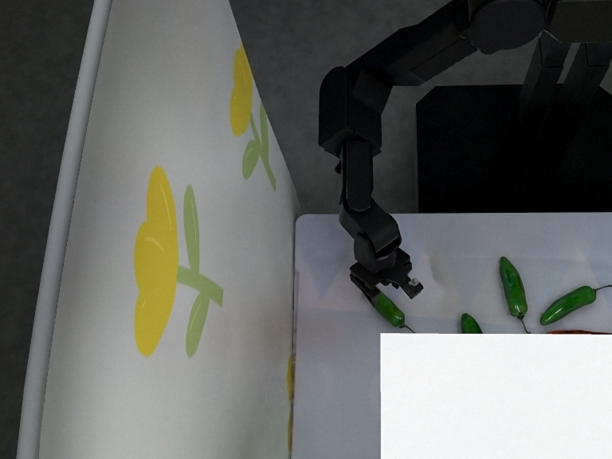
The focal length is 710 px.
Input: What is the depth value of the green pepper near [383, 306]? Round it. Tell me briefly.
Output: Depth: 1.4 metres.
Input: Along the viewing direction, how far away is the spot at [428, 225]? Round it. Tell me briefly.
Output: 1.5 metres.
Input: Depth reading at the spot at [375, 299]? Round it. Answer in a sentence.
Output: I'd say 1.3 metres.
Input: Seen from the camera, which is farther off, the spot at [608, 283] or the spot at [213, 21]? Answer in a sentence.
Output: The spot at [608, 283] sits farther back.
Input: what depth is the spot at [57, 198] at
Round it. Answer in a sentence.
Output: I'd say 0.5 metres.
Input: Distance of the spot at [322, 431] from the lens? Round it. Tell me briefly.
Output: Somewhere near 1.4 metres.
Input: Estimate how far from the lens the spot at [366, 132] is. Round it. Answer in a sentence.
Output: I'd say 1.3 metres.
